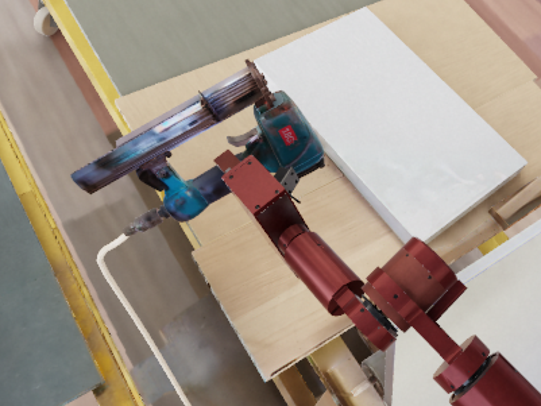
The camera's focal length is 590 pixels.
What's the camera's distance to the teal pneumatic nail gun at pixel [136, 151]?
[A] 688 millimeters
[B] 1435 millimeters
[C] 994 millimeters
[A]
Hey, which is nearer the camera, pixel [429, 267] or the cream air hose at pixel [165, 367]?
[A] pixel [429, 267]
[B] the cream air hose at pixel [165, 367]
[A]
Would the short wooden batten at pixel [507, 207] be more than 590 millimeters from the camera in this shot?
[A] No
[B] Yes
[B]
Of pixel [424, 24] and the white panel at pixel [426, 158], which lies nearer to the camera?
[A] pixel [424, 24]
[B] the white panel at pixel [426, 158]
[B]
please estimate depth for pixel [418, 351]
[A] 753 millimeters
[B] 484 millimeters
[A]
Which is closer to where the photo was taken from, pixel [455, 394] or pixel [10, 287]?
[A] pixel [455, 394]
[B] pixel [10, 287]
[A]
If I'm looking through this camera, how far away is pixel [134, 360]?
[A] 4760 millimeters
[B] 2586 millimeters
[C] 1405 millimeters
[C]
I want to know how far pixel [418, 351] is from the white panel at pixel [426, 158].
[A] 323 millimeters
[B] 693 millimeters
[A]
